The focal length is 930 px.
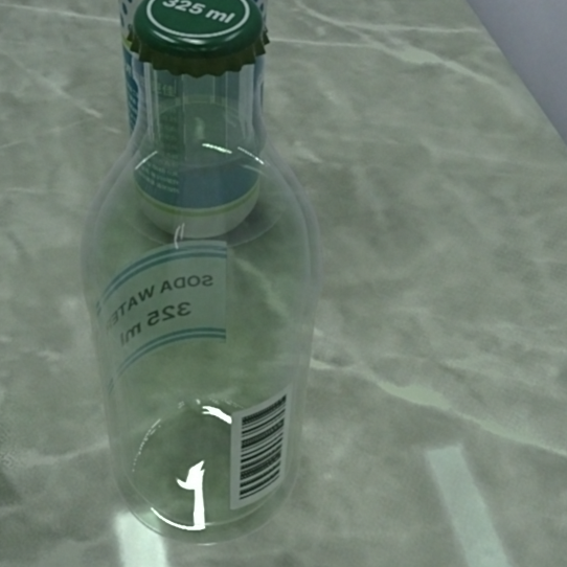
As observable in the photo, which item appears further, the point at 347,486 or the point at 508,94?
the point at 508,94

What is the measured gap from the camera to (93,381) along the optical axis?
335mm

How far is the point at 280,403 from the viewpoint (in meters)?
0.248

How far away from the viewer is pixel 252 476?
0.865ft

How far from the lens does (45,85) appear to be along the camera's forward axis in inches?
18.15

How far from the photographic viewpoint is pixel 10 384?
1.089ft

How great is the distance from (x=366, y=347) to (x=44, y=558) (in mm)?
140

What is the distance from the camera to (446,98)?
470 millimetres

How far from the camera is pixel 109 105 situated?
17.81 inches

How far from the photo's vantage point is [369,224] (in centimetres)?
40.2

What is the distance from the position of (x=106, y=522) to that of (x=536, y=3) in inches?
12.73

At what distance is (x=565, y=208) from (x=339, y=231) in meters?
0.103

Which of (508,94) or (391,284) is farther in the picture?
(508,94)

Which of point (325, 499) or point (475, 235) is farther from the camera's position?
point (475, 235)

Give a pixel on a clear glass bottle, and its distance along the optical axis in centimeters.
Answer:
(229, 356), 22.0 centimeters

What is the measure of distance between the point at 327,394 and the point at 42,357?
106 millimetres

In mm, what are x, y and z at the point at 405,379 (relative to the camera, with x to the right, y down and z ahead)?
(45, 35, 343)

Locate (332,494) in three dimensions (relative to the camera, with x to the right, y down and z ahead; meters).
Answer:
(0.016, 0.070, 0.307)
